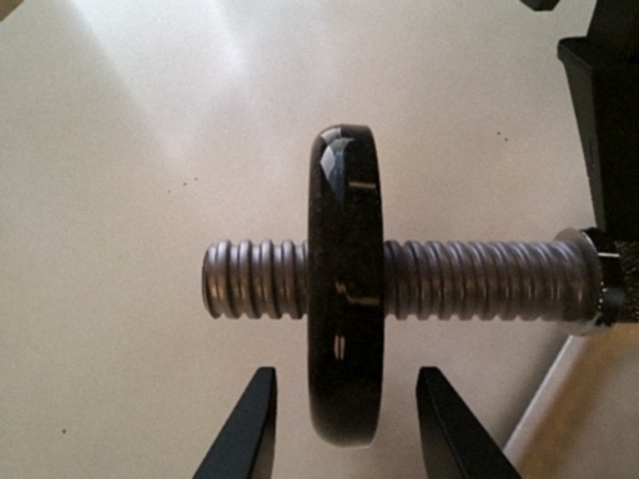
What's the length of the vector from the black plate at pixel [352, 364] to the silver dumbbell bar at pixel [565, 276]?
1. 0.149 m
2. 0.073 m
2
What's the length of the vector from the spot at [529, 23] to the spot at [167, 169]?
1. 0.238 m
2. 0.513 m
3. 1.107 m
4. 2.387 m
1
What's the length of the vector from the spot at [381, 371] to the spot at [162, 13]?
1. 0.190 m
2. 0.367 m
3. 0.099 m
2
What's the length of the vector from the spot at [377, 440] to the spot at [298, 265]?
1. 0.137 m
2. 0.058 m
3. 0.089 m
3
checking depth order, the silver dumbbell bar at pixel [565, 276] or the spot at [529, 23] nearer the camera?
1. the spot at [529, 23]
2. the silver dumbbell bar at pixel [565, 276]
2
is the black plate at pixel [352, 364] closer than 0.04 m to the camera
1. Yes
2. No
2
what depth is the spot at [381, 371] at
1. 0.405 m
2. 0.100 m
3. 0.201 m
2
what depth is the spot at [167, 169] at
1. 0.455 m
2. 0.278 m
2
